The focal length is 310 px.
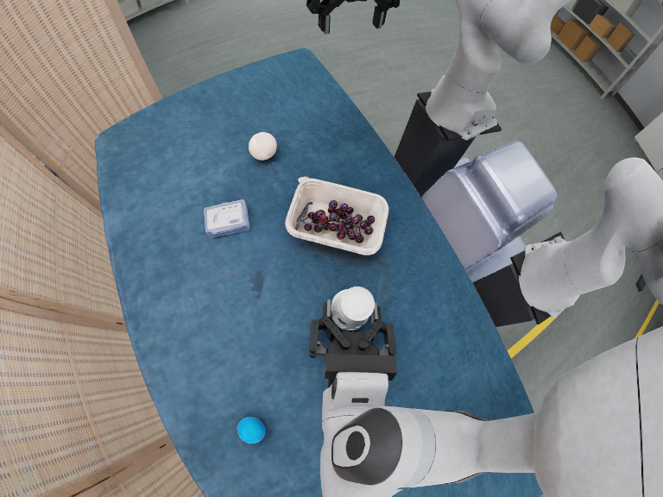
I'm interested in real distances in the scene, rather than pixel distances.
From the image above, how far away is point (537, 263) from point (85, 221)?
1.478m

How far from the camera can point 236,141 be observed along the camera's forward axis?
2.205 feet

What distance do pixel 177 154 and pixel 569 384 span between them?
0.801 m

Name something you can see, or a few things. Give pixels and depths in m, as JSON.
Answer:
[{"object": "plastic box", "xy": [231, 211], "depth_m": 0.582}, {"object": "white paper cup", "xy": [352, 310], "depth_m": 0.456}, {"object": "light beige ball", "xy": [265, 146], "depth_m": 0.609}, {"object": "blue ball", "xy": [249, 430], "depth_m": 0.440}]

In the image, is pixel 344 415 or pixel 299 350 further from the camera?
pixel 299 350

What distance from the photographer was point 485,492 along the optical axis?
1.469 ft

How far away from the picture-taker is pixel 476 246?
0.745 m

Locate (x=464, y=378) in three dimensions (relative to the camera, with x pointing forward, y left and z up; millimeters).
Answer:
(531, -264, -259)

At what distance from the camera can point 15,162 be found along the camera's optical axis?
21.39 inches

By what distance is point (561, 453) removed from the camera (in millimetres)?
101

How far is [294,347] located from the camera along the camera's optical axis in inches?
21.18

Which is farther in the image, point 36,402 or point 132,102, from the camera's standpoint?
point 132,102

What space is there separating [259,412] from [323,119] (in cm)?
66.2

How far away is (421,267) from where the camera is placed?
23.59 inches

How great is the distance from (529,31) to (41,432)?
4.282 ft

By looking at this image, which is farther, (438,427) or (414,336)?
(414,336)

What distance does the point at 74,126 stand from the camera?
2.305 feet

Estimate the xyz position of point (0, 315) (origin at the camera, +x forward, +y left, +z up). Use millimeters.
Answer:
(404, 792, -160)
